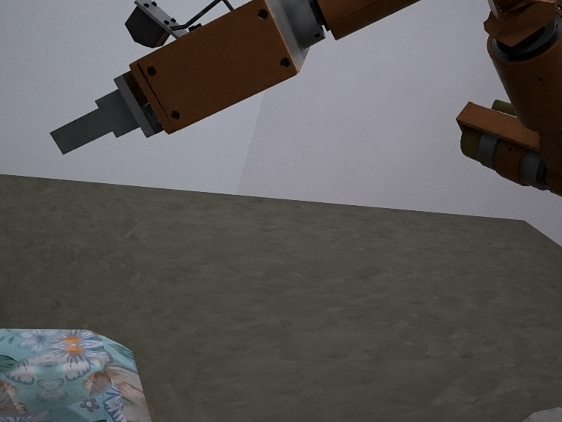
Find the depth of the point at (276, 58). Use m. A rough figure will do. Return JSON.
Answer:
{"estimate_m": 0.30}
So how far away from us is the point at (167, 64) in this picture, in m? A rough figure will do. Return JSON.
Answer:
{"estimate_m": 0.31}
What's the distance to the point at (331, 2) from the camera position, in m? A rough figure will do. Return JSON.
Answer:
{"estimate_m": 0.34}
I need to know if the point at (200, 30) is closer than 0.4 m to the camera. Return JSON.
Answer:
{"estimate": true}
